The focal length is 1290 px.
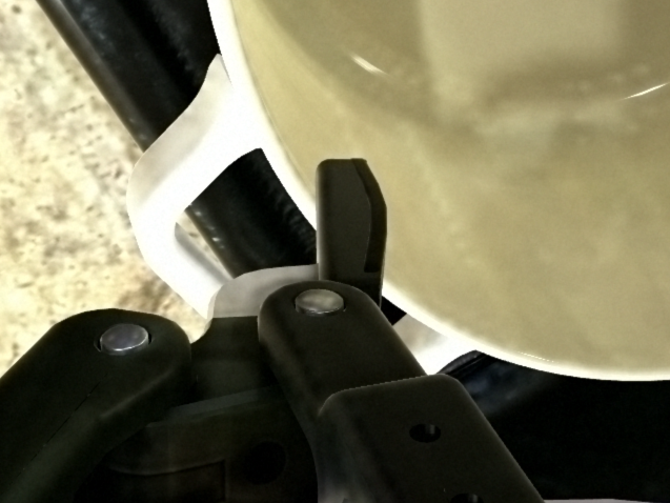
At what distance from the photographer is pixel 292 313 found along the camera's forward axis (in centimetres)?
12.5

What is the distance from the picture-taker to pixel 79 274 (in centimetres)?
44.6

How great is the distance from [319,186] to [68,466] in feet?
0.206

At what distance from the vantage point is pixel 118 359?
11.8 cm

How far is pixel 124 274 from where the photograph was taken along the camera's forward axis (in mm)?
451

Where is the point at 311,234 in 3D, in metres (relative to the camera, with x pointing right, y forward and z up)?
(-0.007, 0.403, 0.005)

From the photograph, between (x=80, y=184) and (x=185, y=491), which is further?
(x=80, y=184)

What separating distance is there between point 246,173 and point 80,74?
6.8 cm

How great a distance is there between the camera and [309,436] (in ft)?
0.369

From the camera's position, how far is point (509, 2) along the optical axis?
34.9 cm

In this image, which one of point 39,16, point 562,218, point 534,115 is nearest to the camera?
point 562,218

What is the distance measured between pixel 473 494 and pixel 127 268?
366mm

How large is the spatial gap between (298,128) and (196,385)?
0.490 feet

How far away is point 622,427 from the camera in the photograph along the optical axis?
417 millimetres

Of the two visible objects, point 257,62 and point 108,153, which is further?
point 108,153

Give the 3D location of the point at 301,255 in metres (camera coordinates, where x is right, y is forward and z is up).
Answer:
(-0.010, 0.402, -0.001)

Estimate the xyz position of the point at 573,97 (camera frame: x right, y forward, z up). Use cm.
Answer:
(6.9, 37.1, 4.5)

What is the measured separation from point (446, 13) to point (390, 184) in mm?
66

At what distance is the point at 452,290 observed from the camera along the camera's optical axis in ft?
0.922

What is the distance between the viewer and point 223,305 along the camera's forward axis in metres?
0.138

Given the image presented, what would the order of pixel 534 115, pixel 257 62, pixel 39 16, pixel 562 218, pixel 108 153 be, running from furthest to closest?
pixel 108 153 → pixel 39 16 → pixel 534 115 → pixel 562 218 → pixel 257 62

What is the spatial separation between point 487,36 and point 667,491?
0.153 m
